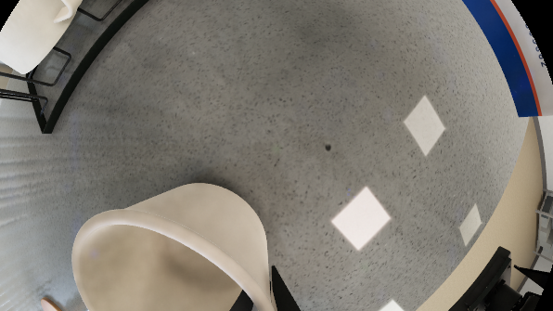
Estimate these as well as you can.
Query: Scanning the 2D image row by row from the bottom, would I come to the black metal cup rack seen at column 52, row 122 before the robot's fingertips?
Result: No.
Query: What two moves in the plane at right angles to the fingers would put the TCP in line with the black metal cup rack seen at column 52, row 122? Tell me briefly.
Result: Shift 23.2 centimeters left and 7.4 centimeters up.
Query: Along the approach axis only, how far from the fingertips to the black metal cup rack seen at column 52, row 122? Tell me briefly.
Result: Roughly 8.6 centimeters ahead of the tips.
